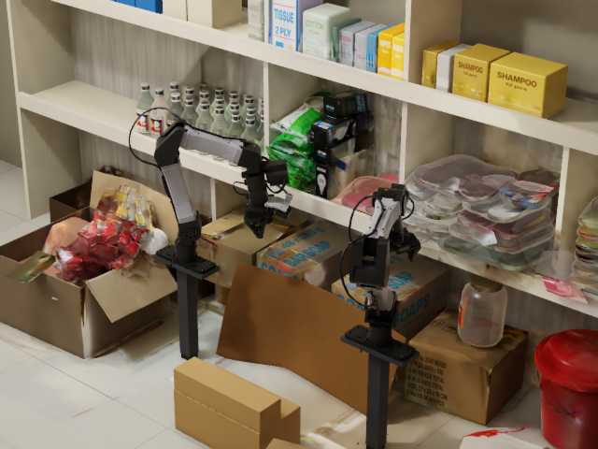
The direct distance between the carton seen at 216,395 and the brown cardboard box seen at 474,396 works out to 2.5 feet.
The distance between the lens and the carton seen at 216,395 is 11.7 feet.
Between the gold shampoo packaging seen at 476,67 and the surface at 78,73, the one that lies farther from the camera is the surface at 78,73.
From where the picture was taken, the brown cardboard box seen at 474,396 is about 12.3 feet away.
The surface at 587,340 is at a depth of 11.9 feet.
